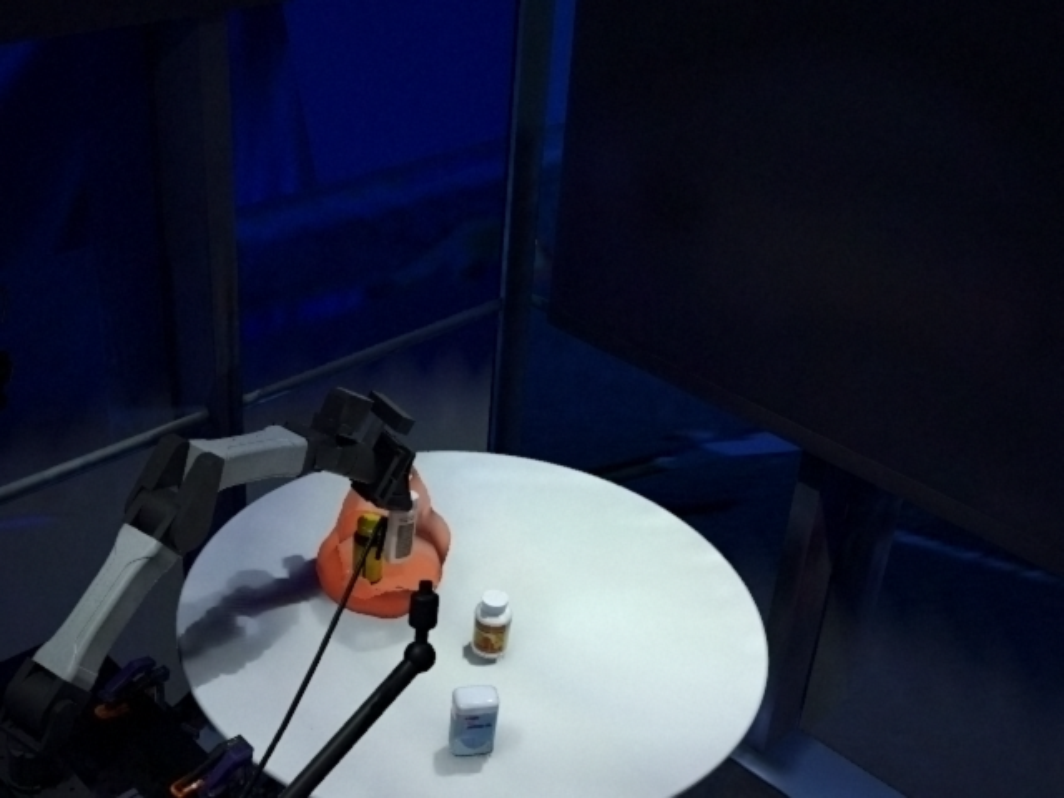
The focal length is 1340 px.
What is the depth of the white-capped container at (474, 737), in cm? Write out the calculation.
True span ≈ 10.0 cm
Opposite edges: (470, 756), (477, 685)
Apparent span = √((477 - 470)² + (756 - 685)²) = 71 px
Distance = focal length × true span / apparent span = 1340 × 10.0 / 71 = 188.7 cm
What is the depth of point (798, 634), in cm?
315.8
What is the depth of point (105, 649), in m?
1.636
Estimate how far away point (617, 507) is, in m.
2.361
